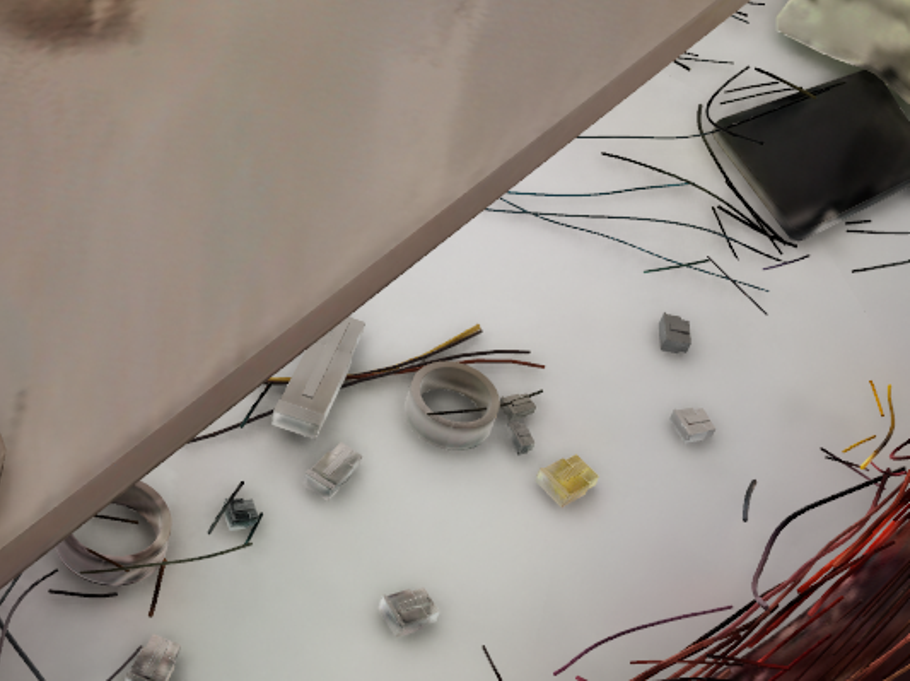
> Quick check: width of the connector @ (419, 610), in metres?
0.023 metres
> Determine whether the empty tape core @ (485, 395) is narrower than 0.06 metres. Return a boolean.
true
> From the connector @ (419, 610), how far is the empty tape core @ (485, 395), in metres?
0.139 metres
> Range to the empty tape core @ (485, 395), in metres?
0.992 metres
